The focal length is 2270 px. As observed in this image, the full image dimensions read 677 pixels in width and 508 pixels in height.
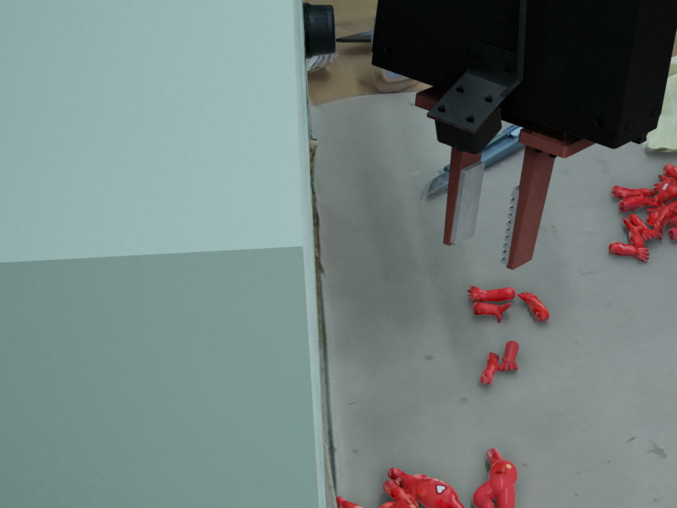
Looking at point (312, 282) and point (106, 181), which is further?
point (312, 282)

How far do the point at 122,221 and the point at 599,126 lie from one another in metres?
0.501

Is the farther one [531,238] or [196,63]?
[531,238]

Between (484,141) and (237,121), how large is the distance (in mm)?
457

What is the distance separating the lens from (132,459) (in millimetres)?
623

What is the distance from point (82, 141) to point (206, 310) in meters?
0.065

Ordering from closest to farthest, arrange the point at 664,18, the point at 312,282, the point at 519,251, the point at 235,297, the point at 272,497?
the point at 235,297
the point at 272,497
the point at 312,282
the point at 664,18
the point at 519,251

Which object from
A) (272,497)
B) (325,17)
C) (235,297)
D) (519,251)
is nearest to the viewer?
(235,297)

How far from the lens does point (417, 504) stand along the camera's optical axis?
110.4 cm

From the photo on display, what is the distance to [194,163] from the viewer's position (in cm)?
61.1

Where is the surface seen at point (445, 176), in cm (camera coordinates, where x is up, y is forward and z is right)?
(4.5, 132.5, 6.2)

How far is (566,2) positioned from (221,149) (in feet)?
1.516

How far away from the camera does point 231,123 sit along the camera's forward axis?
2.051ft

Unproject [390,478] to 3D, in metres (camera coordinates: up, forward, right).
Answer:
(-0.110, 1.118, 0.026)

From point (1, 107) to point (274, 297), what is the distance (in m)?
0.104

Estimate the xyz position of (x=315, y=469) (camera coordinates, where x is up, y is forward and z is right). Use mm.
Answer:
(-59, 628, -6)

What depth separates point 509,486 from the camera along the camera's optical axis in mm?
1108

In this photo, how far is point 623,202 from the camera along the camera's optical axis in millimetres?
1293

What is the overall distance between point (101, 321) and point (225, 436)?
52 millimetres

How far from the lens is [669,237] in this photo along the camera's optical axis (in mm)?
1273

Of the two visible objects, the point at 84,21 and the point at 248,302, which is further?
the point at 84,21

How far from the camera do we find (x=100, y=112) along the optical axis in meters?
0.632

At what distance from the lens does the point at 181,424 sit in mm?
616
